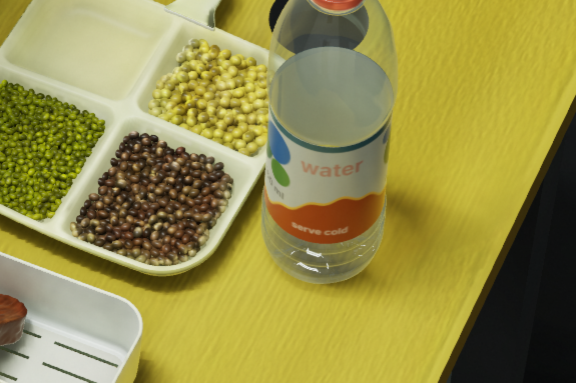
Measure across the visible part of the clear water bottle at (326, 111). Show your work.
Physical span ≈ 6.2 cm
Edges: (268, 109), (392, 114)
Span in the image = sqrt((392 - 268)^2 + (114 - 109)^2) = 124 px
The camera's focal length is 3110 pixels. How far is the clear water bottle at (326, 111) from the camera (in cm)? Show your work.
Depth = focal length * physical span / span in the image = 3110 * 6.2 / 124 = 155.5 cm
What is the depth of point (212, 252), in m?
1.612
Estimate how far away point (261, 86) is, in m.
1.688
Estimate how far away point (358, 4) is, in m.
1.480
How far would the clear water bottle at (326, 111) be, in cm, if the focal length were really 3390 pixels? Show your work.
Depth = focal length * physical span / span in the image = 3390 * 6.2 / 124 = 169.5 cm
